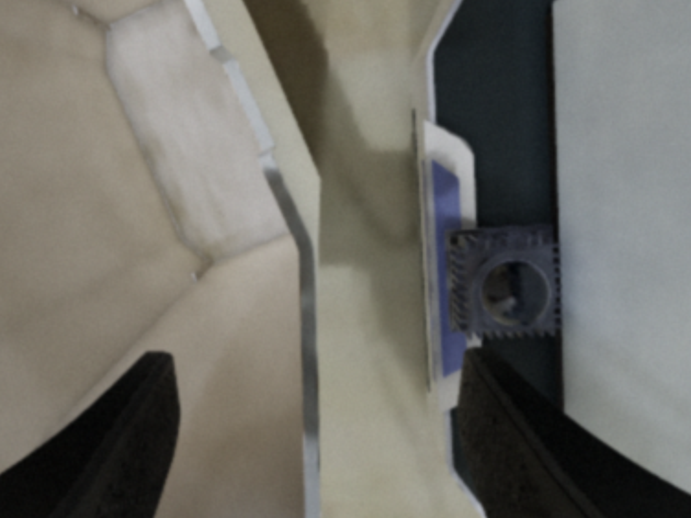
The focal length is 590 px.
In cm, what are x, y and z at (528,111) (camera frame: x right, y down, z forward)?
(12.1, -10.1, 39.5)

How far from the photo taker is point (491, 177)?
418 millimetres

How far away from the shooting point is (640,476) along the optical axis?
93 millimetres

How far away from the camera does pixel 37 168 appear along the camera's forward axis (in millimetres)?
367

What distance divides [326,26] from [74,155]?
0.890ft

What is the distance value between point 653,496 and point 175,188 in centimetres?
53.7

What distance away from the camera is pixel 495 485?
12.0 cm

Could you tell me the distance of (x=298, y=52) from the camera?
1.834 feet

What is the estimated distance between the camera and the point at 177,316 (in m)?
0.399

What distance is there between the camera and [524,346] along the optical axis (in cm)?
42.6

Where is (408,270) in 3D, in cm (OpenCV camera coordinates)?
(6.1, 0.9, 59.8)

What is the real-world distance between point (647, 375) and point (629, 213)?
0.082 m

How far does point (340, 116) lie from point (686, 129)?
35.6cm

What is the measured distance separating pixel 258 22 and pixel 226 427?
465 mm

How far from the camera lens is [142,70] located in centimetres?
54.9

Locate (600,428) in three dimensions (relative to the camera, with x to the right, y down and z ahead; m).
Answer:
(0.149, 0.098, 0.364)

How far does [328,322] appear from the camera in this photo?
60.6 centimetres
